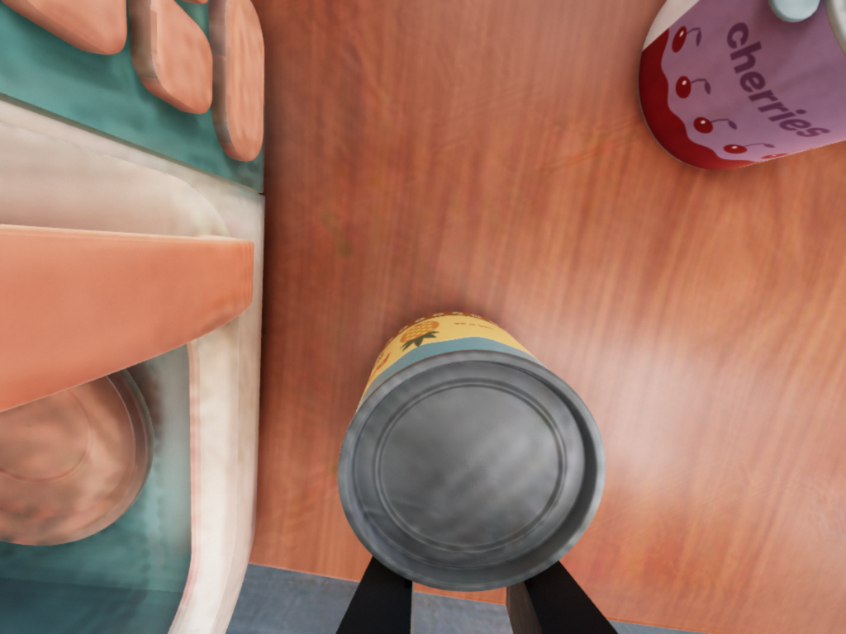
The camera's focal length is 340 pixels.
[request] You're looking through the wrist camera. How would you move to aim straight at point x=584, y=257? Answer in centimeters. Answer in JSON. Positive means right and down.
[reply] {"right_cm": 4.9, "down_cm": -10.0}
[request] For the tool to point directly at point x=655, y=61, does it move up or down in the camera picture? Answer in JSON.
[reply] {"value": "up"}
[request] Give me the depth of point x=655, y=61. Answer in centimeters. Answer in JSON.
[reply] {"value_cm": 10.7}
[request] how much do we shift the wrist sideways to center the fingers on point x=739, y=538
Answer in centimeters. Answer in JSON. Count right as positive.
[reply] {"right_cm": 12.9}
